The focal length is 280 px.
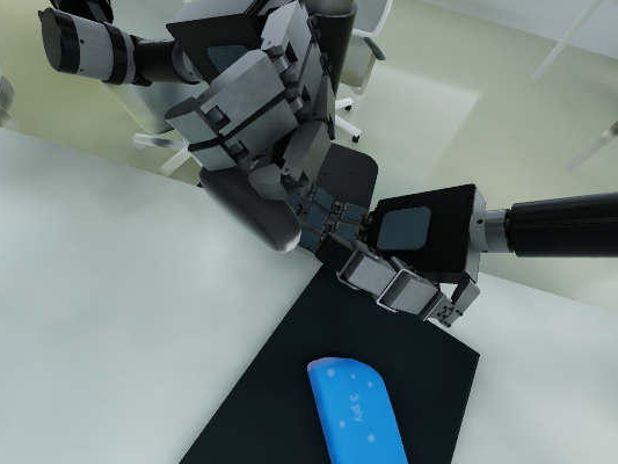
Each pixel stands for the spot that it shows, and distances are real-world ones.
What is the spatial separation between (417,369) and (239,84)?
14.63 inches

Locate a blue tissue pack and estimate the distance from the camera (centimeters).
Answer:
[347, 405], 29.3 centimeters

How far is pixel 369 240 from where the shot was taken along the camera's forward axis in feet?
1.176

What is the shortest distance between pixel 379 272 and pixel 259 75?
0.575ft

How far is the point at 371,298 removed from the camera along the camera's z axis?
0.402 m

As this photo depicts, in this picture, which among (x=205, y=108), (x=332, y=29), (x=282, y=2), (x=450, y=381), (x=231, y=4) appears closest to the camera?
(x=205, y=108)

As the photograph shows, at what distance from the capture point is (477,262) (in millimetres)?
280

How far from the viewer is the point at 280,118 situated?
0.728 feet

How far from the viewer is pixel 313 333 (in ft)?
1.193

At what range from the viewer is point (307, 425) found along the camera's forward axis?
30.9 centimetres

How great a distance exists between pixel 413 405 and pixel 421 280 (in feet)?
0.597

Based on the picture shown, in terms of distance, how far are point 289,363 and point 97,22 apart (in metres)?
0.495

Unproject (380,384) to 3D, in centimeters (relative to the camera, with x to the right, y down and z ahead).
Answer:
(7.9, 16.7, 30.8)

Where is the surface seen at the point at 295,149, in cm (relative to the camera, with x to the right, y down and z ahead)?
(-1.1, -6.8, 23.0)

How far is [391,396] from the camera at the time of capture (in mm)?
337

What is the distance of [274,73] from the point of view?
0.197 meters

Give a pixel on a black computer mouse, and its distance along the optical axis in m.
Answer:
(271, 230), 0.264 m

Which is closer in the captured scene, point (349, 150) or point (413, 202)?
point (413, 202)

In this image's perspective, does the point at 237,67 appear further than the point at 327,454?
No
